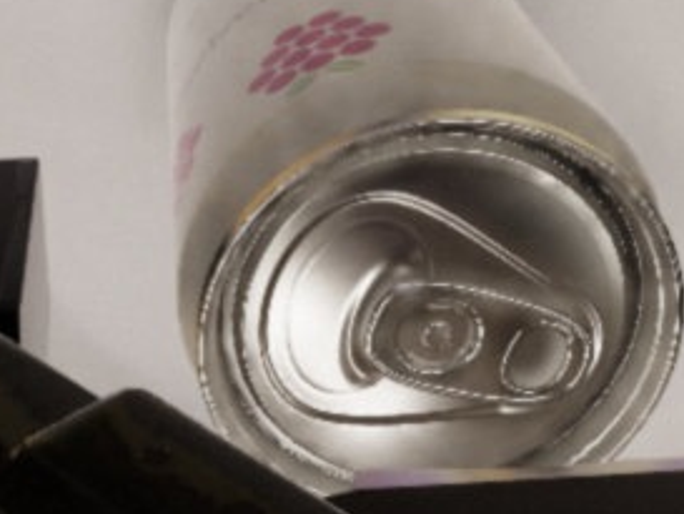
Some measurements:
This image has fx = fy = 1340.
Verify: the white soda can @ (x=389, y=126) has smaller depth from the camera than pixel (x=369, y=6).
yes
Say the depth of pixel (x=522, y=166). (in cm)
14.5
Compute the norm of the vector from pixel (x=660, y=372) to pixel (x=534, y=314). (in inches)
0.6
